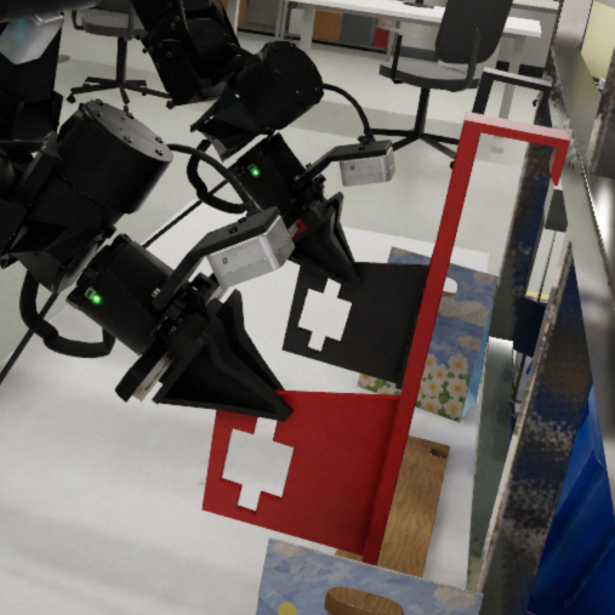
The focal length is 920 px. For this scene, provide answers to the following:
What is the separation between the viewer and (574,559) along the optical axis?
0.809 metres

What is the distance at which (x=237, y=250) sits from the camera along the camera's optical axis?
0.530 m

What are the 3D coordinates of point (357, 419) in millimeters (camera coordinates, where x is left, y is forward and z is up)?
(-31, 578, -69)

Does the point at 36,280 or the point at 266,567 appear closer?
the point at 266,567

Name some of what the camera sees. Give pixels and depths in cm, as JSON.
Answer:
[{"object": "red flat bracket", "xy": [354, 476], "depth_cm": 59.4}]

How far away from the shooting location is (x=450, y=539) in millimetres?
799

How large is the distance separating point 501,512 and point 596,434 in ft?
0.484

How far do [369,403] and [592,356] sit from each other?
7.24 inches

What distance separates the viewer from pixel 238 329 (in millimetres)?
589

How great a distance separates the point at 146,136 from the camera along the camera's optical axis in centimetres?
56.0

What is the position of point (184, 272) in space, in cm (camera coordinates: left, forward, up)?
(7.2, 53.8, 2.1)

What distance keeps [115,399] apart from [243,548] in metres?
0.251

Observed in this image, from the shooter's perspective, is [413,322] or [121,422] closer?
[413,322]

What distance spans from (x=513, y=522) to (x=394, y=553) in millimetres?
113

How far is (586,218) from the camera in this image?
52.2 cm

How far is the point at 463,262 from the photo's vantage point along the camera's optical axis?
4.715 feet

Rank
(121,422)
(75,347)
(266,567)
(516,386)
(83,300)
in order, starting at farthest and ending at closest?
(516,386)
(121,422)
(75,347)
(83,300)
(266,567)

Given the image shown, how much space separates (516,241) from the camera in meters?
1.295
